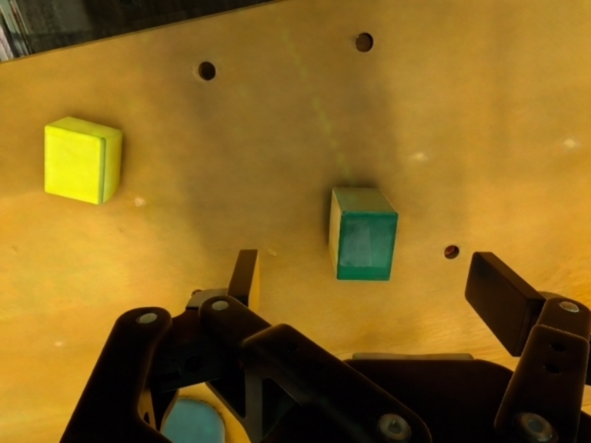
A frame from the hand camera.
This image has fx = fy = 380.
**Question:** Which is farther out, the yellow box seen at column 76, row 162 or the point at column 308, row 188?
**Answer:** point at column 308, row 188

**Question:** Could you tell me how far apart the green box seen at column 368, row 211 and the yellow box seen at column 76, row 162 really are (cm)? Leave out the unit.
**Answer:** 14.1

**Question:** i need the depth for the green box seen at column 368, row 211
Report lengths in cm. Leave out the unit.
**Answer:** 18.3

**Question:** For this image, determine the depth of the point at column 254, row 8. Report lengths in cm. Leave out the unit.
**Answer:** 18.8

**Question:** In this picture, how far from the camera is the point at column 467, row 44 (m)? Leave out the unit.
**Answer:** 0.195

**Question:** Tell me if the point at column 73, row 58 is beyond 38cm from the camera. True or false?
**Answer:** False

